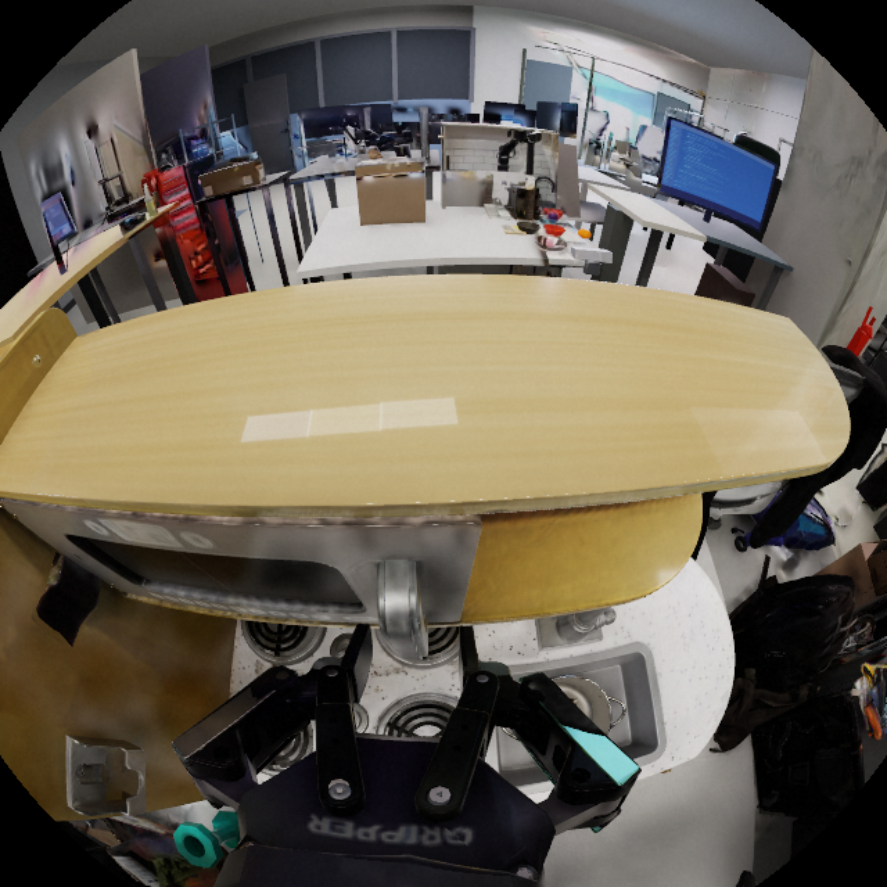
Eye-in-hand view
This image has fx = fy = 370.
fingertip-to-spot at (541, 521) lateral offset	Right 10 cm.
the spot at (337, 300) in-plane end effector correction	Left 4 cm and up 17 cm.
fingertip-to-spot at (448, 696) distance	32 cm.
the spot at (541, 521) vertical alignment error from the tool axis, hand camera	Up 2 cm.
